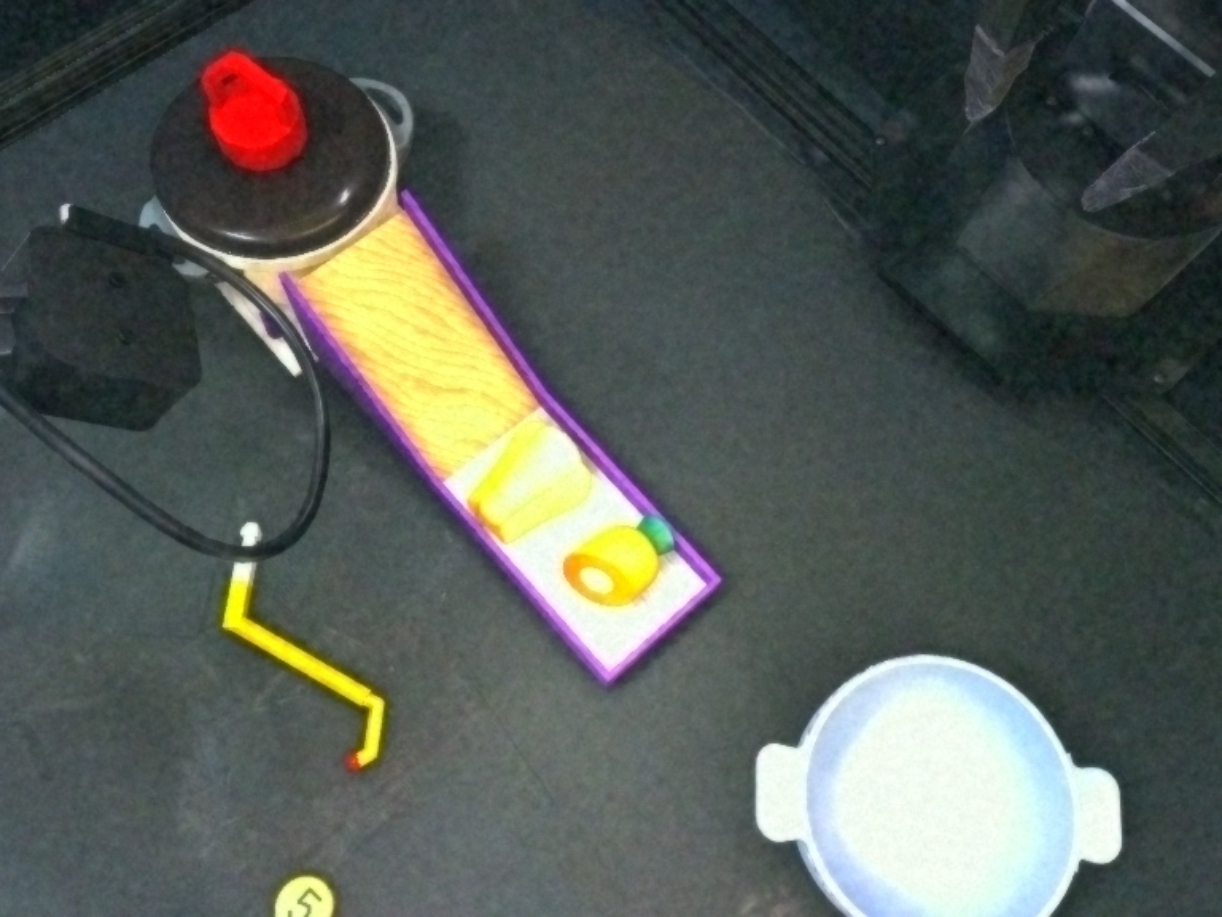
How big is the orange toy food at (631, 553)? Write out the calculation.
Actual size ~ 5.3 cm
Opposite edges: (579, 593), (667, 527)
Size in the image = sqrt((667 - 579)**2 + (593 - 527)**2) = 110 px
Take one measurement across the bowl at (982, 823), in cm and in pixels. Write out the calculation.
Actual size ~ 12.2 cm
Opposite edges: (835, 905), (1034, 706)
Size in the image = sqrt((1034 - 835)**2 + (905 - 706)**2) = 281 px
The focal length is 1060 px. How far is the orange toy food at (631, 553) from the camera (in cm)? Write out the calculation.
Depth = focal length * actual size / size in the image = 1060 * 5.3 / 110 = 51.1 cm
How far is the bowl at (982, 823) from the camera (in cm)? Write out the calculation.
Depth = focal length * actual size / size in the image = 1060 * 12.2 / 281 = 46.0 cm
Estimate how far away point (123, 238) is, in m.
0.317
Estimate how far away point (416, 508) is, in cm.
52.3
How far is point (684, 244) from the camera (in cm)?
58.7
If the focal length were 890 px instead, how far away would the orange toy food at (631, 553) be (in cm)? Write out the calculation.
Depth = focal length * actual size / size in the image = 890 * 5.3 / 110 = 42.9 cm
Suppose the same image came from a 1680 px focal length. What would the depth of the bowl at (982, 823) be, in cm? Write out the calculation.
Depth = focal length * actual size / size in the image = 1680 * 12.2 / 281 = 72.9 cm
